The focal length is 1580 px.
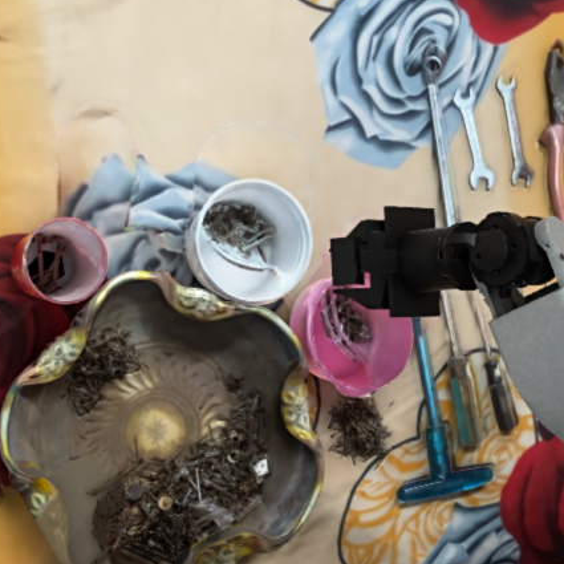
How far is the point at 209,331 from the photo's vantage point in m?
1.54

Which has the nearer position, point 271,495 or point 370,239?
point 370,239

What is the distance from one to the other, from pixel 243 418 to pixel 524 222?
14.76 inches

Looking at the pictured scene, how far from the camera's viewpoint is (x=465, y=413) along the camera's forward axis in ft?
5.32

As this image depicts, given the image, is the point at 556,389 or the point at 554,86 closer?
the point at 556,389

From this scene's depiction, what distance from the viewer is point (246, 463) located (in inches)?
61.36

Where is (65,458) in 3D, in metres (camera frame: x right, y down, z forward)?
(-0.205, 0.167, 1.505)

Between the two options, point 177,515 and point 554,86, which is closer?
point 177,515

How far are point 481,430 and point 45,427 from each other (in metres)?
0.45

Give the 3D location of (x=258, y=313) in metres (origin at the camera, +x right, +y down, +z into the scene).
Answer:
(-0.022, 0.030, 1.490)

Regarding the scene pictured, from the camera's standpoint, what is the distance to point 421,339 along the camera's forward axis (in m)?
1.62

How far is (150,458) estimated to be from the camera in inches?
60.22

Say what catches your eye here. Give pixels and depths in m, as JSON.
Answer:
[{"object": "white plastic cup", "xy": [292, 219], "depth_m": 1.525}, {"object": "red plastic cup", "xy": [88, 258], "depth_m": 1.466}, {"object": "large ornate metal bowl", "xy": [57, 459], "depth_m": 1.502}, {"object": "large long screwdriver", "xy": [461, 396], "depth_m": 1.622}]

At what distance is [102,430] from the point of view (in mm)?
1518

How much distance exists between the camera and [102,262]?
1.42 metres

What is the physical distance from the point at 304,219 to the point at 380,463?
0.28m

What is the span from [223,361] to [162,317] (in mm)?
77

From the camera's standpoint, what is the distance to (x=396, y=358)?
5.089 feet
